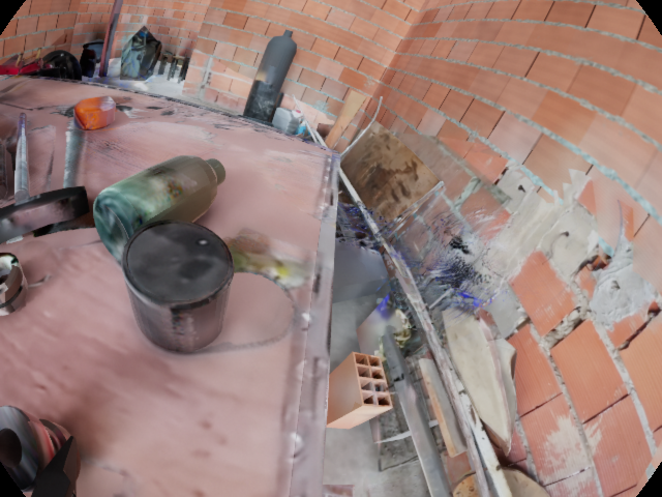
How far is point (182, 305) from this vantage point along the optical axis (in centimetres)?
11.2

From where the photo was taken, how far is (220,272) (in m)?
0.136

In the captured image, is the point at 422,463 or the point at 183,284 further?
the point at 422,463

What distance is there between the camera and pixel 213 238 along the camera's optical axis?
151 millimetres

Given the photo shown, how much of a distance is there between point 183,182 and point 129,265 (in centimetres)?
9.0

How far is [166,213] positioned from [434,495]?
908 millimetres

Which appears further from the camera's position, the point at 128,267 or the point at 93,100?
the point at 93,100

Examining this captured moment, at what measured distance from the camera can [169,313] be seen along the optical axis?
0.365ft

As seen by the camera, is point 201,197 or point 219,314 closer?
point 219,314

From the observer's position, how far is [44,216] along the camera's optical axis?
0.421 feet

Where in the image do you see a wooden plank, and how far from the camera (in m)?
[433,376], 0.792 m

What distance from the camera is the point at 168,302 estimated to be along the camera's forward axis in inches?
4.25

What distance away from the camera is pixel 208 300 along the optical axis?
4.75 inches

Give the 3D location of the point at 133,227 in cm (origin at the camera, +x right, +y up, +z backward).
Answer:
(-12.1, 1.3, -13.6)

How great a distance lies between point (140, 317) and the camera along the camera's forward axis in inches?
4.70

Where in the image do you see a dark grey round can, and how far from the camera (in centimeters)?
[169, 328], 12.0 centimeters

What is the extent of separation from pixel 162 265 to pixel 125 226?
0.046 meters

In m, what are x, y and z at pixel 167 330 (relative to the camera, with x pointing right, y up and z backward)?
(-0.087, -0.044, -0.121)

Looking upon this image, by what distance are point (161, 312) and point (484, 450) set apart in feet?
3.208
